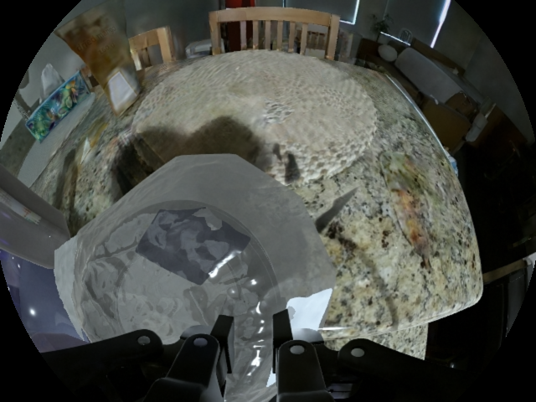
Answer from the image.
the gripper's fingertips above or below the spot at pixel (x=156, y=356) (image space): above
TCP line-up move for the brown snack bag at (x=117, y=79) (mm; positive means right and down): -255, -274
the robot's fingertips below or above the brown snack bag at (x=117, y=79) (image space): below
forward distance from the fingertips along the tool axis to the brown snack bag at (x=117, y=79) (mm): 107
